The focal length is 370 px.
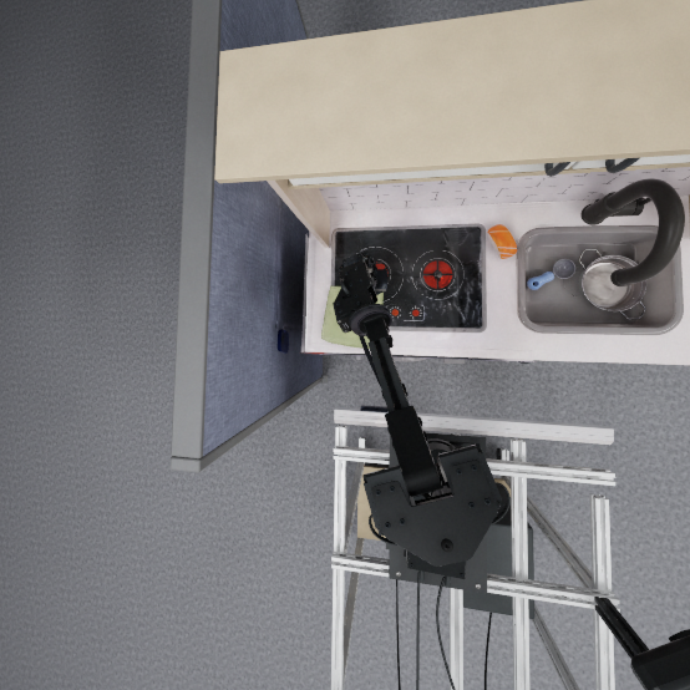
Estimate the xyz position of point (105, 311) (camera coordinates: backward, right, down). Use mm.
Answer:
(-1475, -1007, -146)

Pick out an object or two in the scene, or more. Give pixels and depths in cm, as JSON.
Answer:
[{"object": "silver metal pot", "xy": [598, 292], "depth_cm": 72.3}]

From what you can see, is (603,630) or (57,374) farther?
(57,374)

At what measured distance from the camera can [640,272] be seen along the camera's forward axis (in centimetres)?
52.8

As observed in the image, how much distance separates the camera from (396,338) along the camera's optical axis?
0.707m

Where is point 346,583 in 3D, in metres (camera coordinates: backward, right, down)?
(-1.406, -0.006, 0.803)

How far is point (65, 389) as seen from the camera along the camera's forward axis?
1.512 m

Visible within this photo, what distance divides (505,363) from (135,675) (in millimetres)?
1799

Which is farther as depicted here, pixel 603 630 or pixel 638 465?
pixel 638 465

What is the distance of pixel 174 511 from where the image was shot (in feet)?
4.834

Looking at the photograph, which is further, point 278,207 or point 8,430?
point 8,430

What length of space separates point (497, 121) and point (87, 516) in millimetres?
1905

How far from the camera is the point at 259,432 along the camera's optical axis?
4.653ft

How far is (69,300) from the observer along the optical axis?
4.900 feet

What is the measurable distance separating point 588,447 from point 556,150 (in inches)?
50.22

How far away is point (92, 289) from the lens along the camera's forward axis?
1.478m

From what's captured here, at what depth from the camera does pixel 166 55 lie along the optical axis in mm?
1391

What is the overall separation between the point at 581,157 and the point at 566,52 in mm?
76
